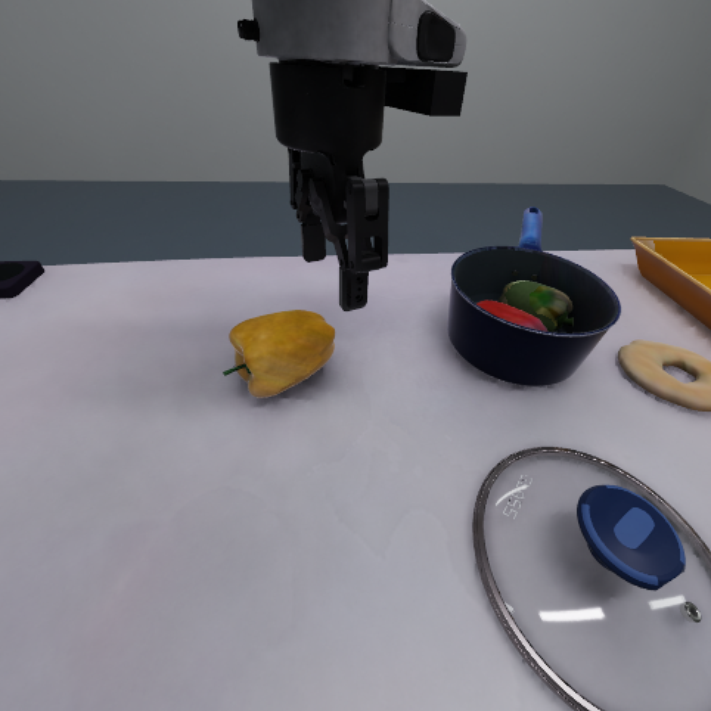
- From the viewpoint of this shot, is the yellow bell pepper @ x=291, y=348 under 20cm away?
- no
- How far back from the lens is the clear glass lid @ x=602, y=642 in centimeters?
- about 22.2cm
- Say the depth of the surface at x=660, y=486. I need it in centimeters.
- about 30.2cm
